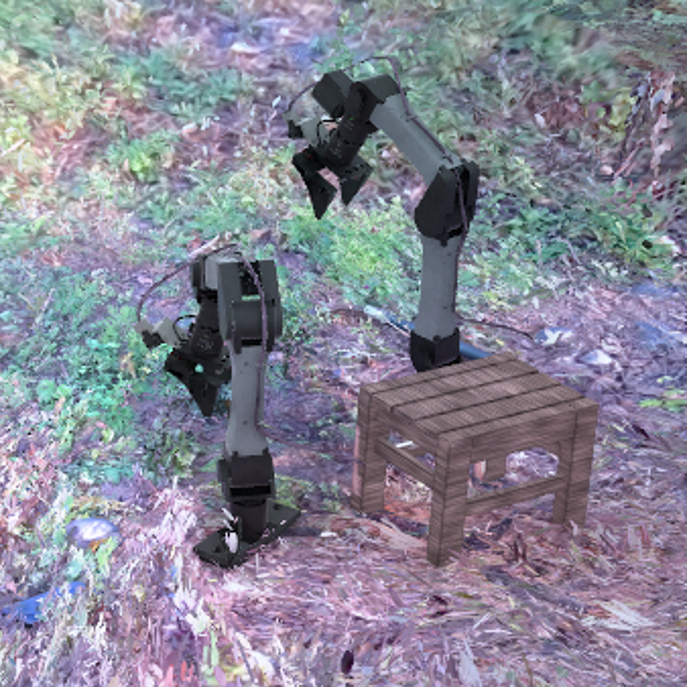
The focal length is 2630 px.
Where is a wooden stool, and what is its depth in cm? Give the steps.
Position in the image: (431, 405)
Opposite edges: (351, 487), (595, 430)
Span in the image = √((595 − 351)² + (487 − 430)²) = 251 px
True span ≈ 41.0 cm
Distance from the camera = focal length × true span / span in the image = 2630 × 41.0 / 251 = 429.6 cm
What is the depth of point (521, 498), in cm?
427.0
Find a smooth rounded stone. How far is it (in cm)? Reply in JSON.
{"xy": [84, 531], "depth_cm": 429.5}
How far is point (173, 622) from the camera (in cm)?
405.6
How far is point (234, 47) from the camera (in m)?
6.272
